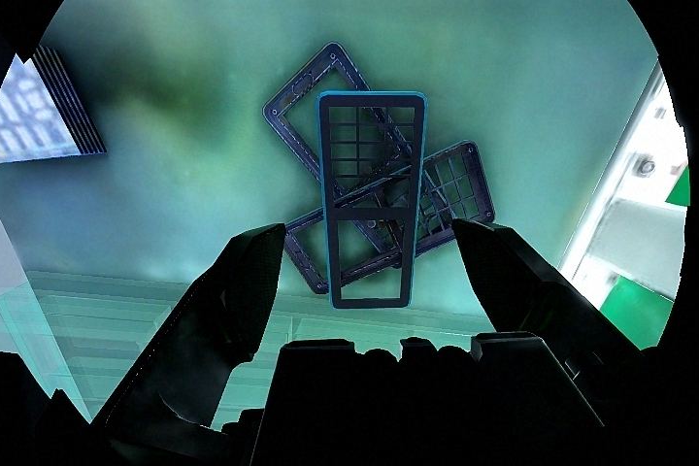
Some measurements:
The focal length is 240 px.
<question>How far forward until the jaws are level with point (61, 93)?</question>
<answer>Point (61, 93) is 5.6 cm ahead.</answer>
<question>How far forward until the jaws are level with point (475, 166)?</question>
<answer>Point (475, 166) is 4.3 cm ahead.</answer>
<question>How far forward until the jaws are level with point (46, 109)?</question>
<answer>Point (46, 109) is 4.8 cm ahead.</answer>
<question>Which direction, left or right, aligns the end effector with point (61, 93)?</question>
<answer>Left, judging by the image.</answer>
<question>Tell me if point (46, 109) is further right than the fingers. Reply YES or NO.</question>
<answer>NO</answer>
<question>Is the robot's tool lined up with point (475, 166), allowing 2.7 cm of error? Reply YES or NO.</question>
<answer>NO</answer>
